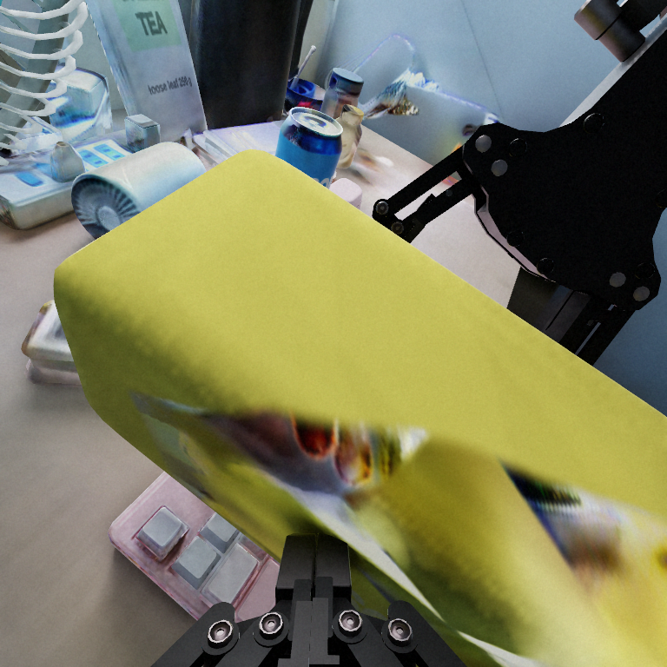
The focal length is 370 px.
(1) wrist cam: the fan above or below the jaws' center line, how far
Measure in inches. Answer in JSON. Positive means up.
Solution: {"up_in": 5.5}
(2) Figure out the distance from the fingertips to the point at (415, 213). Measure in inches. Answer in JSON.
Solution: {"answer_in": 4.7}
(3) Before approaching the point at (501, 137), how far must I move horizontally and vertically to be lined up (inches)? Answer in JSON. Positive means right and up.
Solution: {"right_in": 2.5, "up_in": 4.9}
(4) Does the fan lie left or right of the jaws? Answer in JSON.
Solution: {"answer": "left"}
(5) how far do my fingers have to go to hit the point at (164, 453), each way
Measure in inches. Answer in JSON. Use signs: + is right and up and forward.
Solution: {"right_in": -2.2, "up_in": 0.5, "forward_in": 1.0}
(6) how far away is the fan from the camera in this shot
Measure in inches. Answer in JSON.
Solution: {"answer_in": 6.5}
